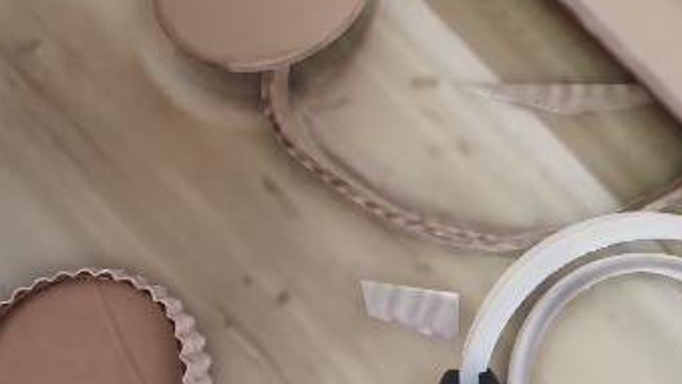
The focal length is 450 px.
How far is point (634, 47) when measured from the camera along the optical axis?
0.12 metres

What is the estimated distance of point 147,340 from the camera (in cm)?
17.6

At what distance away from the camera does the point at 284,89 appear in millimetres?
176

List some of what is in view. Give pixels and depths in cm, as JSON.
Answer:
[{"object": "brown corrugated strip", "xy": [278, 97], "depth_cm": 16.9}]

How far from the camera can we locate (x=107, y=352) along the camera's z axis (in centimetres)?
17.9

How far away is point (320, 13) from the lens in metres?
0.16

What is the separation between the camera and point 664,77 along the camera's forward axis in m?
0.12
